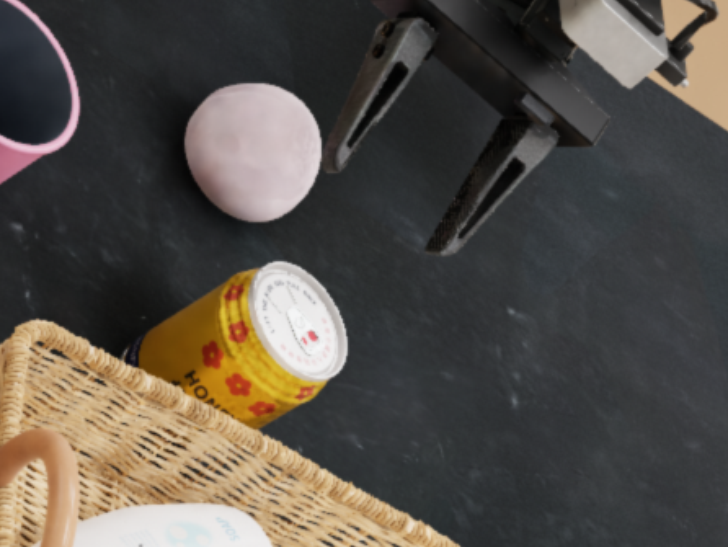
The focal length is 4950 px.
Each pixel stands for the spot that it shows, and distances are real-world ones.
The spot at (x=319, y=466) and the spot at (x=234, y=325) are 0.5 feet apart.
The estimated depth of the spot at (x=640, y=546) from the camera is 7.9 feet.
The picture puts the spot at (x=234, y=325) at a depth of 7.1 feet.
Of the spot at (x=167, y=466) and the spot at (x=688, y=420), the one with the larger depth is the spot at (x=688, y=420).
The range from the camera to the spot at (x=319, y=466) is 7.5 feet.
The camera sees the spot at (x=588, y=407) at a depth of 8.0 feet.
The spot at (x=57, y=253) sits 7.3 feet from the camera.
